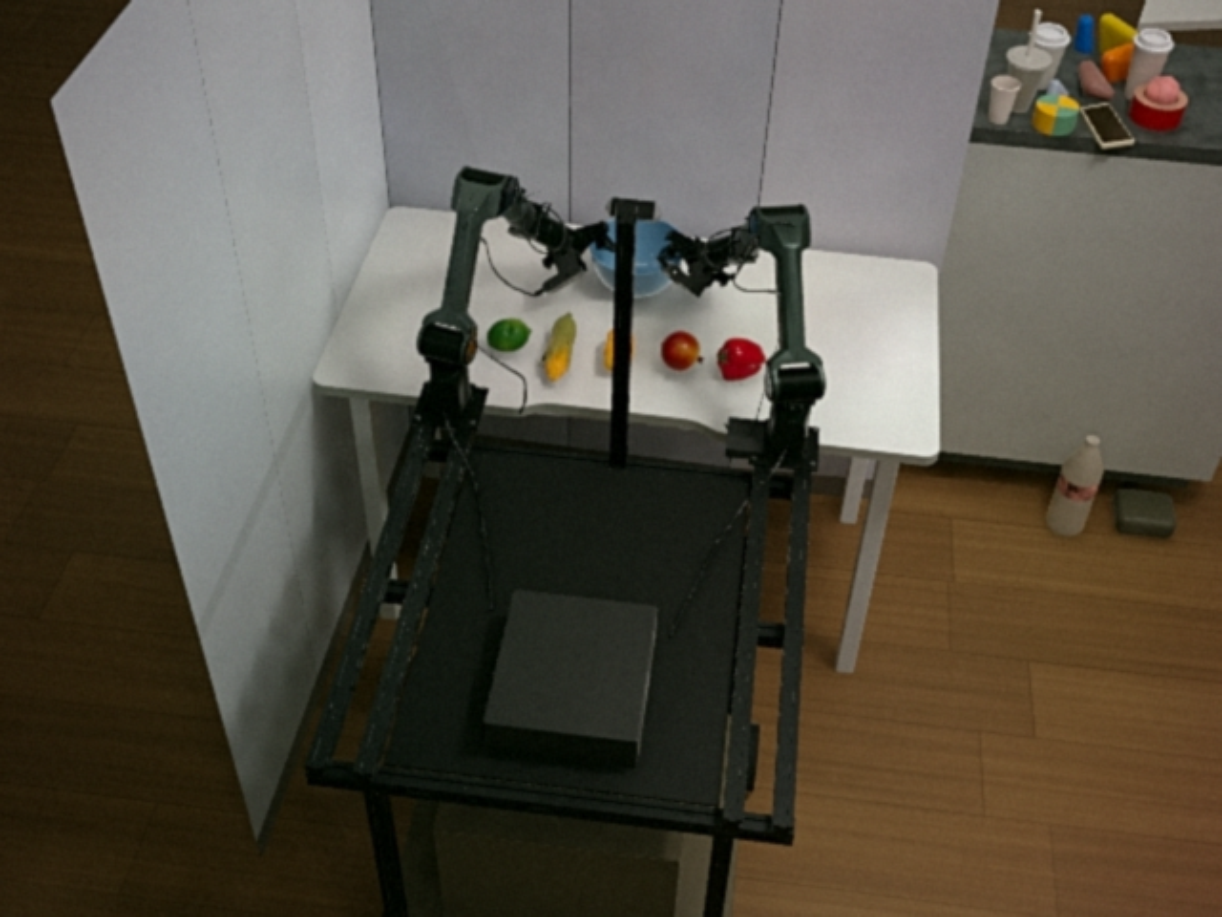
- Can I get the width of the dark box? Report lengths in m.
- 0.2 metres
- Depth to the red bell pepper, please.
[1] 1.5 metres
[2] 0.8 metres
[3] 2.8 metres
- 3
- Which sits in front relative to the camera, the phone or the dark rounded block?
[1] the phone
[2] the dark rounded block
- 1
